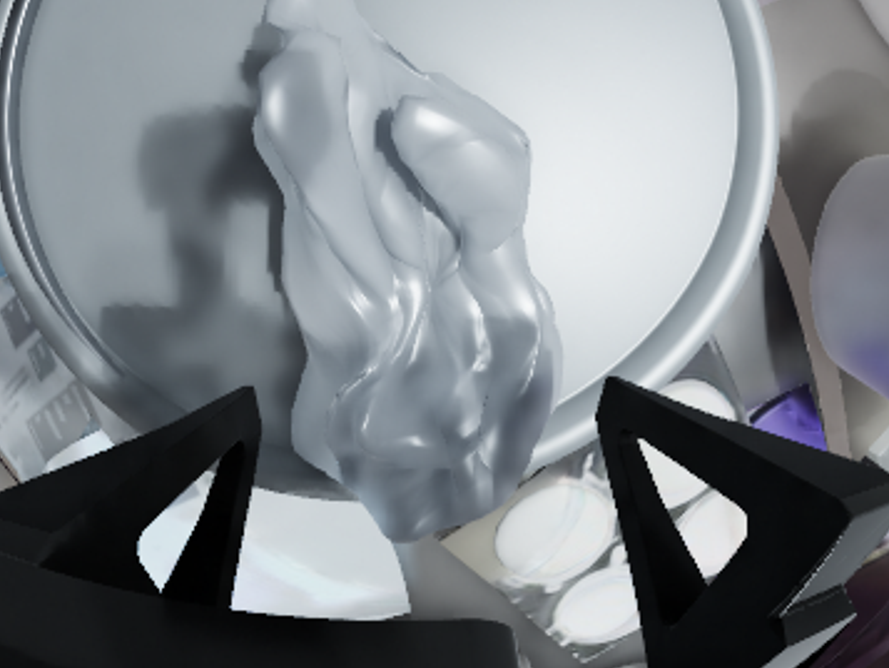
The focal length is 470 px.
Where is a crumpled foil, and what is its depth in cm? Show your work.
Position in the image: (427, 223)
Opposite edges: (282, 255), (525, 224)
Size in the image = √((525 - 282)² + (255 - 224)²) = 245 px
Actual size ≈ 7.0 cm
Distance = focal length · actual size / size in the image = 470 · 7.0 / 245 = 13.4 cm
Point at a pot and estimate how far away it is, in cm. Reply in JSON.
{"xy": [877, 345], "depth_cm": 26.5}
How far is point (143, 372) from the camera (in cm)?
19.0
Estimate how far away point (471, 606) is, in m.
0.448
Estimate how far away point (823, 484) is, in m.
0.044
